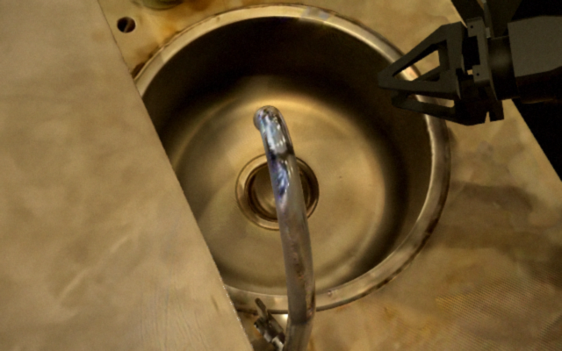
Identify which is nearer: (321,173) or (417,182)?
(417,182)

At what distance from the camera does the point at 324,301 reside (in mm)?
952

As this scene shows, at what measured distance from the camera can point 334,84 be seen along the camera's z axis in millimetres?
1193

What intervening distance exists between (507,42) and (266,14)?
39.8cm

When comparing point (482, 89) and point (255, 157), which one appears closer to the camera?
point (482, 89)

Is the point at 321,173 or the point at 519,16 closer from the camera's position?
the point at 321,173

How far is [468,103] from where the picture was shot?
0.77 metres

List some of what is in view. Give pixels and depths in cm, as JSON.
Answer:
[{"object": "metal tap lever", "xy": [262, 326], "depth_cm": 87.7}, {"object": "chrome tap spout", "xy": [271, 138], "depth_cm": 66.8}]

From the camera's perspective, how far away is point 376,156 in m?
1.18

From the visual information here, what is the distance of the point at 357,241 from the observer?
1.14 m

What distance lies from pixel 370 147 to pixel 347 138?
3.5 centimetres

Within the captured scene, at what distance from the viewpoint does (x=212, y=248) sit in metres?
1.13

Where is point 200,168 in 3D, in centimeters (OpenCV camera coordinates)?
(-10.9, -0.9, 116.7)

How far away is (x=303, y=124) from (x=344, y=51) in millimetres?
132

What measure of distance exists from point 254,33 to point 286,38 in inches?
1.78

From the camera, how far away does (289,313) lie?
2.260 ft

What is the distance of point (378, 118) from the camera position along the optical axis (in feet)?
3.86

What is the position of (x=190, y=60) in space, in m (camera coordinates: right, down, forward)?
(-0.115, -0.146, 1.089)
